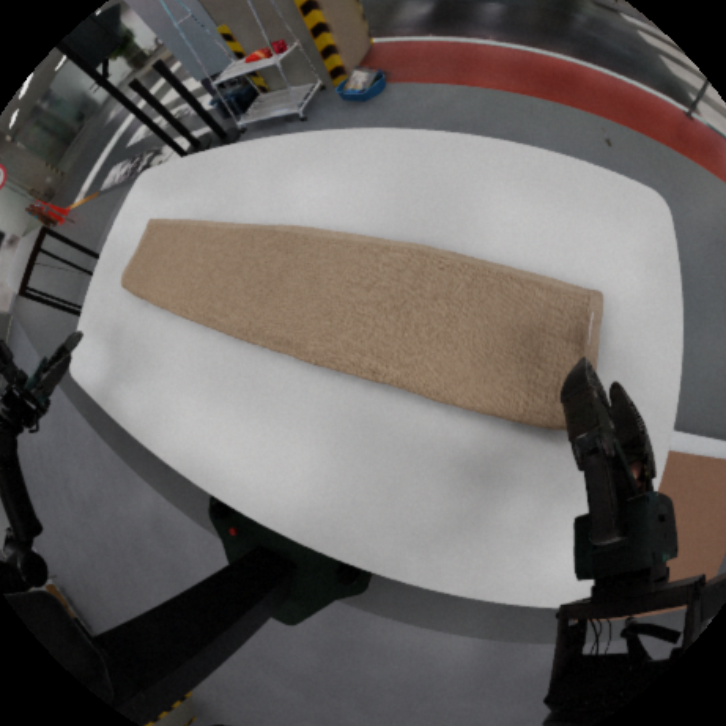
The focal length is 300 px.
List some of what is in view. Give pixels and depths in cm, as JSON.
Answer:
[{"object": "rack", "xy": [276, 60], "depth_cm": 100.4}, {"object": "long beige towel", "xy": [509, 367], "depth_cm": 28.0}, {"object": "blue bin", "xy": [363, 95], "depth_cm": 130.8}]

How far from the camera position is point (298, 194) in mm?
387

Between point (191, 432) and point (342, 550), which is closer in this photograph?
point (342, 550)

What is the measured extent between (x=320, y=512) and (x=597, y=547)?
284 mm

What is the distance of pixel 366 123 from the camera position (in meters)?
1.336

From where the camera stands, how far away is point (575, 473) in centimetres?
25.3

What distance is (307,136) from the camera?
1.329 feet

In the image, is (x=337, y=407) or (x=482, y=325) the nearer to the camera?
(x=482, y=325)

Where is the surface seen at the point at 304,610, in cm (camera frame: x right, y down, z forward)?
(-19.7, 82.9, 75.8)

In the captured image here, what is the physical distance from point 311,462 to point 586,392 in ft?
0.933

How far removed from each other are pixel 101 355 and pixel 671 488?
185.2cm

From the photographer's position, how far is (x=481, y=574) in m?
0.264

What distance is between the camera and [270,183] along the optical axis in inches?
16.02

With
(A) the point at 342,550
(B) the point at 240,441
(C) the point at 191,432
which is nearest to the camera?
(A) the point at 342,550

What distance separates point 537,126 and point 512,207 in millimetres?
1532

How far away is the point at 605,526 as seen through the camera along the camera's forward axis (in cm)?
11.2

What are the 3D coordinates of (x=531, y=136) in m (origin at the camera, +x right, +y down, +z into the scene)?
(0.882, -1.179, 1.079)

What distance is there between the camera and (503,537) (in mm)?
265
